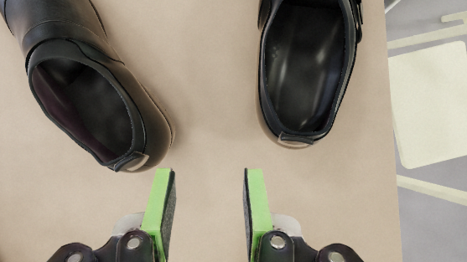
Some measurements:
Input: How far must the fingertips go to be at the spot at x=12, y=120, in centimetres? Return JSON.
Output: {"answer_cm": 32.3}
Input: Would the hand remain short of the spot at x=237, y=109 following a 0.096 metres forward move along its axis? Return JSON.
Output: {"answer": true}
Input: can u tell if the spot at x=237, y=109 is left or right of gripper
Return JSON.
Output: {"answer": "right"}
